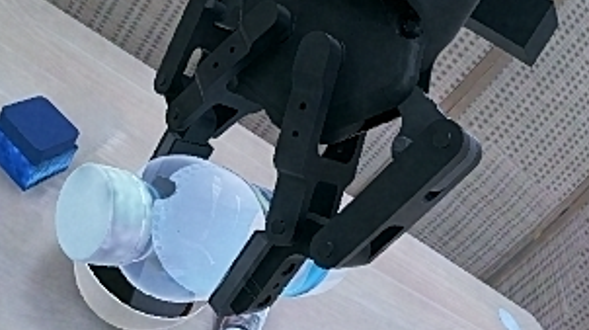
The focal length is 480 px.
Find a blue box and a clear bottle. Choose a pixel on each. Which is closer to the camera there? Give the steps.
Blue box: at (39, 143), depth ≈ 36.9 cm
Clear bottle: at (201, 211), depth ≈ 15.7 cm
Compare the depths: 15.7 < 36.9
Closer: clear bottle
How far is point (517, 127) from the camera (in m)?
1.13
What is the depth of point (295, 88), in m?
0.15
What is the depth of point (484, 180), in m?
1.20
